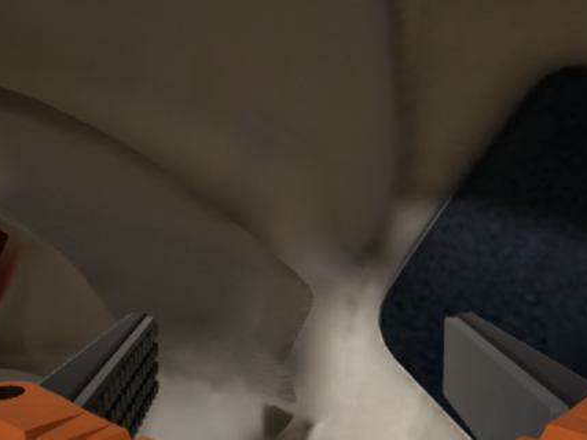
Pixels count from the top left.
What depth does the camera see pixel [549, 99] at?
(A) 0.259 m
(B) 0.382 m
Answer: A
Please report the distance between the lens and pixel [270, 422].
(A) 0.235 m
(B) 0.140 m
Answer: A
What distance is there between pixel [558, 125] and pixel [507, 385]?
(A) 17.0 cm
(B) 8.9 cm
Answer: A
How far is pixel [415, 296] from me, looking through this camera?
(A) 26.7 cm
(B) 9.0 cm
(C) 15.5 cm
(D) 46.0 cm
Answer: A
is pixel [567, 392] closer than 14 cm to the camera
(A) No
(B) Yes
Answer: B
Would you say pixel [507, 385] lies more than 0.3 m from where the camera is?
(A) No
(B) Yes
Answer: A
